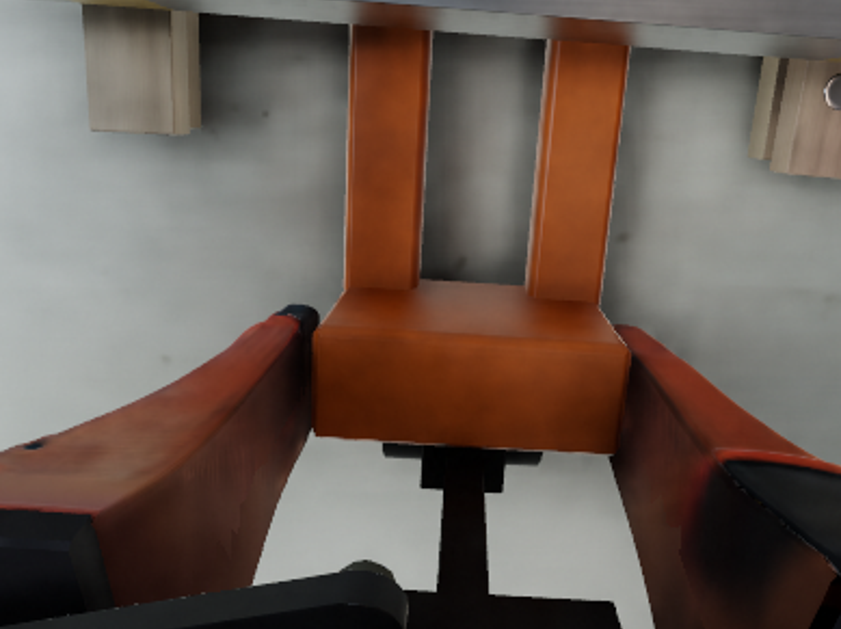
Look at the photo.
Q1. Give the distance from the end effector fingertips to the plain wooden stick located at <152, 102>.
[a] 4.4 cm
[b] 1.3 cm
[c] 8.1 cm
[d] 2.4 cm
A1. c

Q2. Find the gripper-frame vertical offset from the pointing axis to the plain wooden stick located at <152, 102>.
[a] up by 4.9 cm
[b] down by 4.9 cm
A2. a

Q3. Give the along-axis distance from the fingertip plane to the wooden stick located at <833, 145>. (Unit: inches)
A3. 0.6 in

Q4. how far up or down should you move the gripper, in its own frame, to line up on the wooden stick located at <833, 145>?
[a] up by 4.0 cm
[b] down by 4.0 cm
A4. a

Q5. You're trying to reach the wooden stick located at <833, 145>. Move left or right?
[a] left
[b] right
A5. b

